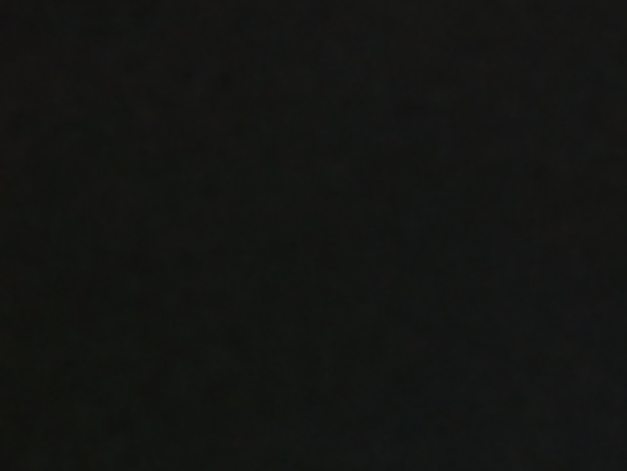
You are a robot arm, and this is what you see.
the spot at [310, 138] depth (centimeters): 17.4
the spot at [310, 25] depth (centimeters): 17.9
the spot at [67, 305] depth (centimeters): 17.1
